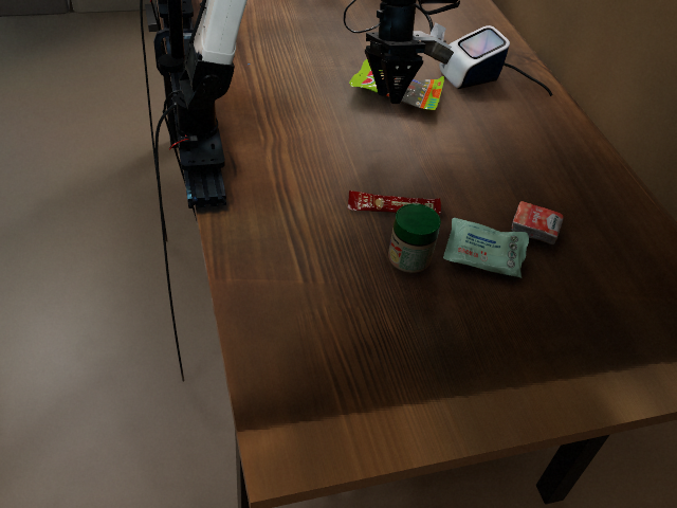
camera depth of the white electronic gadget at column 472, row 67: 1.4 m
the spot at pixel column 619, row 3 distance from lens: 1.3 m
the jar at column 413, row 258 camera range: 1.0 m
